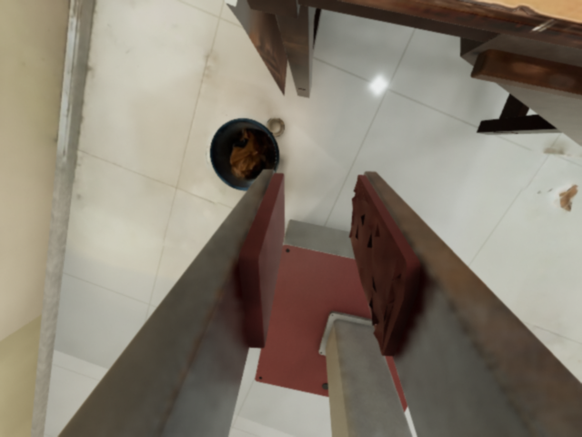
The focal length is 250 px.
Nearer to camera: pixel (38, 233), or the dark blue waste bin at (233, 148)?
dark blue waste bin at (233, 148)

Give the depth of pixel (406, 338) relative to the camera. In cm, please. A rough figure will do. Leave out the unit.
4

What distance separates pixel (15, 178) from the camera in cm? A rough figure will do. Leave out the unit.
89

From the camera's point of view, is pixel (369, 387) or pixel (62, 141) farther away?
pixel (62, 141)

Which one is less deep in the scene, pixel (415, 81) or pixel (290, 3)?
pixel (290, 3)

